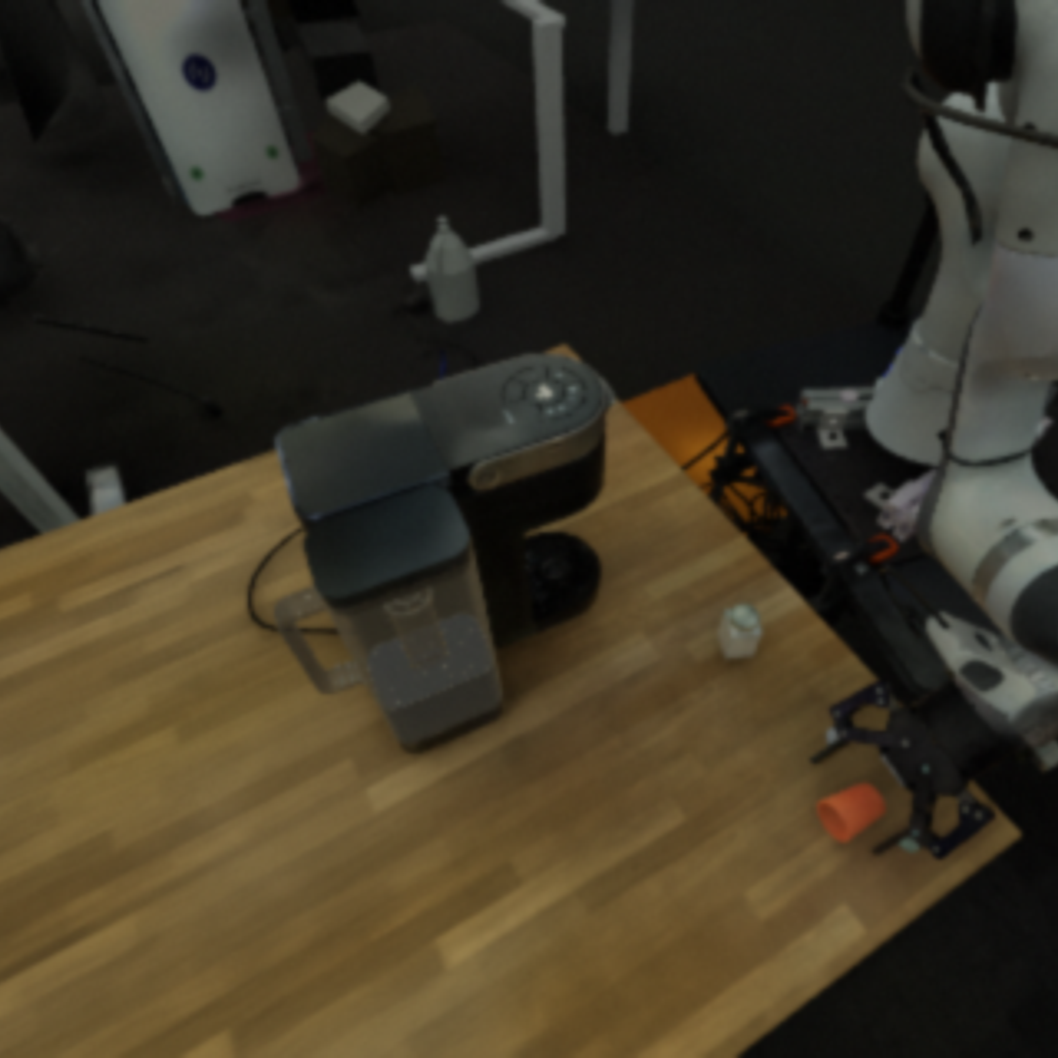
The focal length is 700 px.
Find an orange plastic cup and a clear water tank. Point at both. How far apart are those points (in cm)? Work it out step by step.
Orange plastic cup: pixel (851, 805), depth ≈ 66.5 cm
Clear water tank: pixel (414, 646), depth ≈ 58.8 cm
Offset across the image ≈ 43.2 cm
Depth offset = 66.5 − 58.8 = 7.7 cm
Distance = √(offset across the image² + depth offset²) = √(43.2² + 7.7²) = 43.9 cm
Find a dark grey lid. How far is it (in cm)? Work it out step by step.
Position in the image: (352, 547)
Edges: (310, 573), (462, 517)
Apparent span = √((462 − 310)² + (573 − 517)²) = 162 px
Actual span ≈ 12.0 cm
Distance from the camera = focal length × actual span / apparent span = 700 × 12.0 / 162 = 51.9 cm
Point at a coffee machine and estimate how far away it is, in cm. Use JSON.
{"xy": [553, 461], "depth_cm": 61.9}
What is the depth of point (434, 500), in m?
0.558
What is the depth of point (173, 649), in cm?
82.8
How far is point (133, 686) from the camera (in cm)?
79.9
